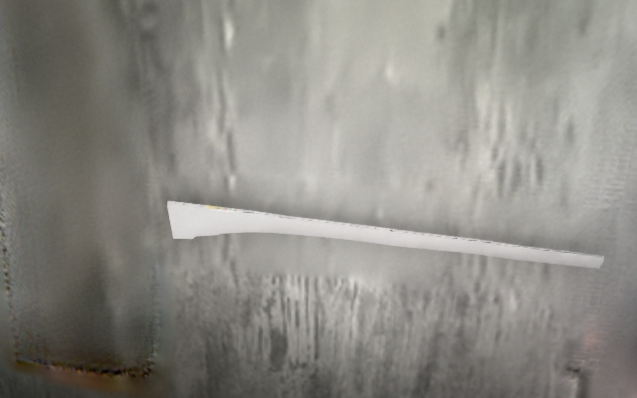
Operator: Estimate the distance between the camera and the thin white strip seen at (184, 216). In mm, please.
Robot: 165
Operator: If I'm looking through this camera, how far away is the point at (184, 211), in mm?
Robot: 164
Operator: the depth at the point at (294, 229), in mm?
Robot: 162
